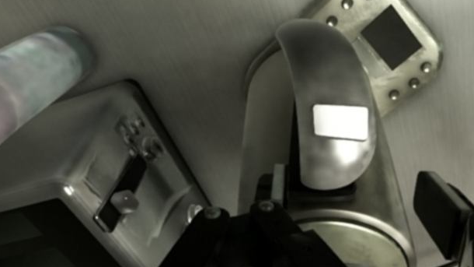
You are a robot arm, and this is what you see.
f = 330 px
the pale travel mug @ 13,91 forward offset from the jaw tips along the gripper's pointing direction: 11.7 centimetres
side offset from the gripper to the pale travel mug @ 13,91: 27.1 centimetres left
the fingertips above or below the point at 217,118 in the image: Below
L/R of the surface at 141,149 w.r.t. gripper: Left
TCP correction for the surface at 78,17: 27.7 centimetres left; 7.8 centimetres up
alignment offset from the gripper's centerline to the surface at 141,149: 20.3 centimetres left; 7.1 centimetres down
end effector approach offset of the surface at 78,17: 23.6 centimetres
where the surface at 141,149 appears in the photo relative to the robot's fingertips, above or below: Above
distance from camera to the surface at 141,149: 39.0 centimetres
